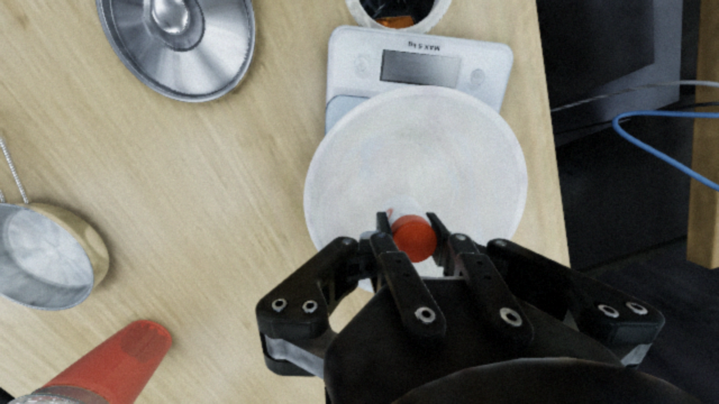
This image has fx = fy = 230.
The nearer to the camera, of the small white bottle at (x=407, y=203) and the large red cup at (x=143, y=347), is the small white bottle.
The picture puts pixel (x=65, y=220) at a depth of 22.2 centimetres.
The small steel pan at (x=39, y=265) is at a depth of 25.5 centimetres.
